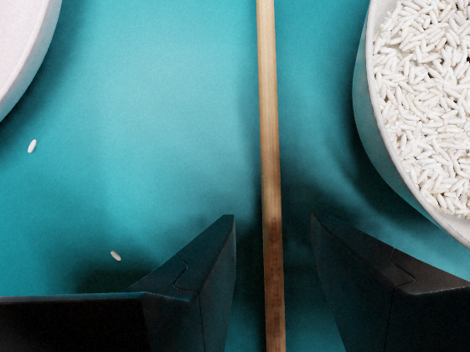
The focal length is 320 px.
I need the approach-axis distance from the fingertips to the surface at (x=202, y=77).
Around 34mm to go.
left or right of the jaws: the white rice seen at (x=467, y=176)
Pretty sure it's right.
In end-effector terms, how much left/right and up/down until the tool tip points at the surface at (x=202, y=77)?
26mm left and 48mm up should do it.
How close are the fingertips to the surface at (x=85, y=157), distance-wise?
78mm in a straight line.
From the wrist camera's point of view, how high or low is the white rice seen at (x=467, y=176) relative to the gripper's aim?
The white rice seen at (x=467, y=176) is 16mm up.
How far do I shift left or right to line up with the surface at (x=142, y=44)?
I'd say 50mm left.
